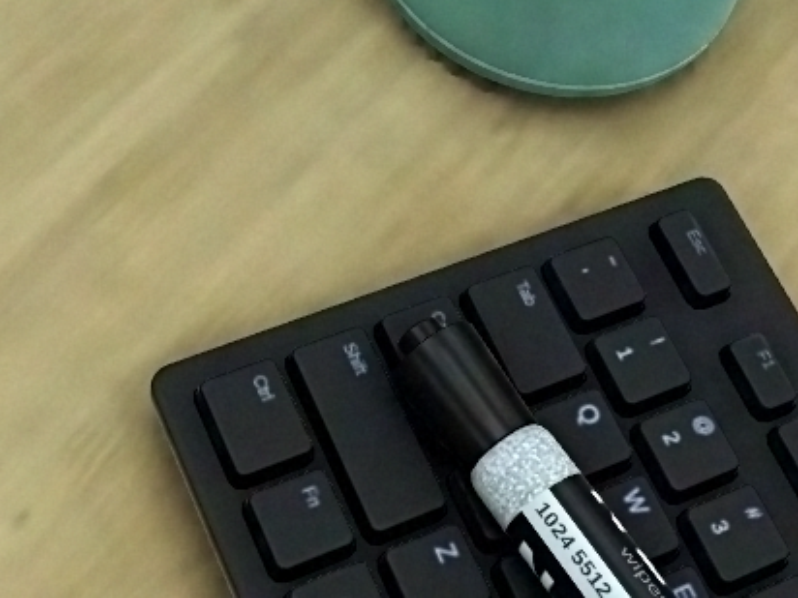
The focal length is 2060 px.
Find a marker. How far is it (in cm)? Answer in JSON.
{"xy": [508, 480], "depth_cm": 36.6}
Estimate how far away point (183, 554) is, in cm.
38.8
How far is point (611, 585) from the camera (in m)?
0.356
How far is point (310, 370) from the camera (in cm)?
38.9
